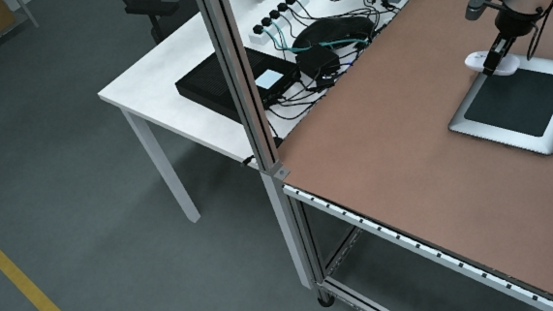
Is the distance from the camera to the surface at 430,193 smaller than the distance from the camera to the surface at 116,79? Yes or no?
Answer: yes
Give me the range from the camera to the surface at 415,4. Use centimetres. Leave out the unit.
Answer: 143
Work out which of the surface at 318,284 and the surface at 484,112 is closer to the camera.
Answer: surface at 484,112
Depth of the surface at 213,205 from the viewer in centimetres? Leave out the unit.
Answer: 204
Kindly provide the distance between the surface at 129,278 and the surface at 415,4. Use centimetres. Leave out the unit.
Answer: 150
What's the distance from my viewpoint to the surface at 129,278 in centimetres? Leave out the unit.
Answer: 187
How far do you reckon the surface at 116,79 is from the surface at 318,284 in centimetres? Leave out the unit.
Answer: 96
